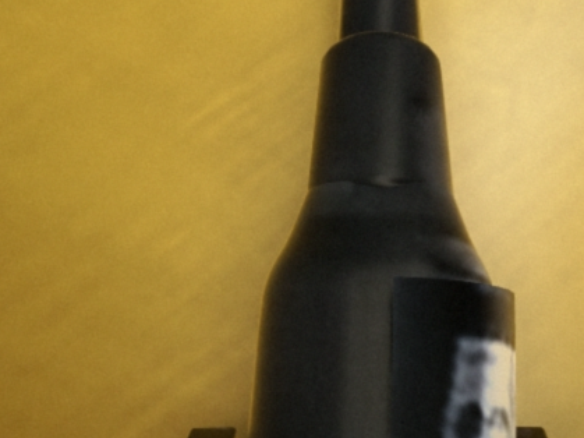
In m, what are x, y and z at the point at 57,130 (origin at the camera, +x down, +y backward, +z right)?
(-0.017, -0.188, -0.044)

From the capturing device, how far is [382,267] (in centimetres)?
12.7

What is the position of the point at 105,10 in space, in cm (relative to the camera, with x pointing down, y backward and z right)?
(-4.1, -19.3, -3.6)

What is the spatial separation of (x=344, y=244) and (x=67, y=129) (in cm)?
7.9

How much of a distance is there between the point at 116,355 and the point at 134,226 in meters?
0.024

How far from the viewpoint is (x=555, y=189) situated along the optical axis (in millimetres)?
177

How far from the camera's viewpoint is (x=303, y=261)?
13.1 cm

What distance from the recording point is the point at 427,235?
130 mm

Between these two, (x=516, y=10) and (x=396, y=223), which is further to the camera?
(x=516, y=10)

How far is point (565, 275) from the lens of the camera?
0.568 ft

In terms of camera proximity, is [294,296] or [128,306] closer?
[294,296]

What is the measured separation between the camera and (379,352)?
12.4 centimetres

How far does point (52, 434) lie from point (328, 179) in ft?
0.244

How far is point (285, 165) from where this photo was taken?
0.599ft

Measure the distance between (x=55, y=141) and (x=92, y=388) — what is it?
47 millimetres

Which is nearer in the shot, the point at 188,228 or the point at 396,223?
the point at 396,223

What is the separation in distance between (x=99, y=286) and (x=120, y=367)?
15 millimetres

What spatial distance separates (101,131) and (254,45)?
34mm

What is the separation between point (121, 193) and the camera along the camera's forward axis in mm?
184

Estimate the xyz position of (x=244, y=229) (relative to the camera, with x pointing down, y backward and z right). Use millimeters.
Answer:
(2, -180, -9)

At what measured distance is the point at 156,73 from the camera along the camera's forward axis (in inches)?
7.44
